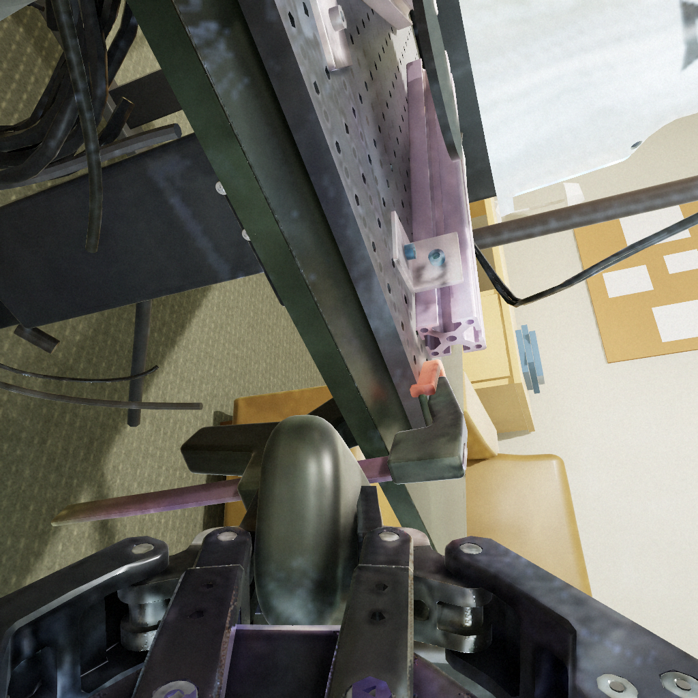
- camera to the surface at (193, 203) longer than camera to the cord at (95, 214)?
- yes
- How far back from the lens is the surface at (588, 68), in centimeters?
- It's about 25.6cm away.
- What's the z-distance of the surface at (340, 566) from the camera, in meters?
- It's roughly 0.128m from the lens.
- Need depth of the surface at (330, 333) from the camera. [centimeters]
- It's 22.6cm away.
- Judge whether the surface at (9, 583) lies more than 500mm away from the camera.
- yes
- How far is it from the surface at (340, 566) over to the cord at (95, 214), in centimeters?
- Roughly 18.3cm in a straight line.
